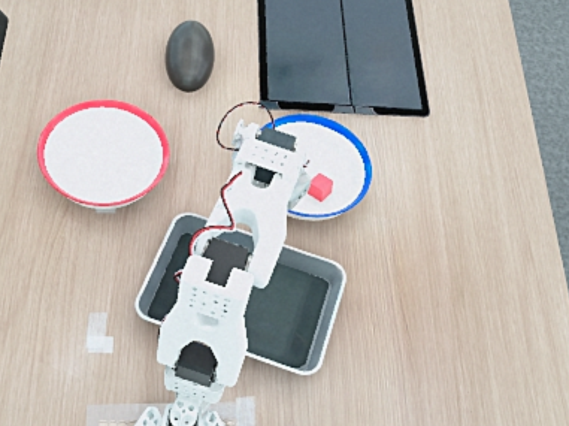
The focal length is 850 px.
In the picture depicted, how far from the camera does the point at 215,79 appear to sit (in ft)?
3.449

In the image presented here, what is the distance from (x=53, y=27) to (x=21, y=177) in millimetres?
230

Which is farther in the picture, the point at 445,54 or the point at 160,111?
the point at 445,54

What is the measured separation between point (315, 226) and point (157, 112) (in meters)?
0.236

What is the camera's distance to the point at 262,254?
633mm

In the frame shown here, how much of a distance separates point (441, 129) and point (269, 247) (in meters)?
0.488

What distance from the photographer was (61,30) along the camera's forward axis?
1.057 m

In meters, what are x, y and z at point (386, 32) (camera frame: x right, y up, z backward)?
(0.134, 0.238, -1.135)

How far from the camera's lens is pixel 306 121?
0.996 metres

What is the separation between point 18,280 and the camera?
862mm

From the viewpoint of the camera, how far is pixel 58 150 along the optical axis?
0.942 metres

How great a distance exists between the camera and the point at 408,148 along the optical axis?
103.8 cm

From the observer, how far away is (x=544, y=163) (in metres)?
2.049

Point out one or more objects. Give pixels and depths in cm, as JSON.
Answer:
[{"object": "black rectangular panel", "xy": [315, 51], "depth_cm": 109.6}, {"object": "mouse", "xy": [188, 72], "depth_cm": 101.8}, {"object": "red rimmed white dish", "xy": [118, 147], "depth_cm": 96.6}, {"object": "red block", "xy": [320, 184], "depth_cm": 95.5}, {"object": "grey tray", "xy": [305, 262], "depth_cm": 91.0}]

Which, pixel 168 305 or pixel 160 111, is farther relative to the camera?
pixel 160 111

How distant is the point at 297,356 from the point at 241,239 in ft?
0.461

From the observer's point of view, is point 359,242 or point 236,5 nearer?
point 359,242

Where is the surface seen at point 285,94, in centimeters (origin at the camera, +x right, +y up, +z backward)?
(0.2, 14.5, -104.8)
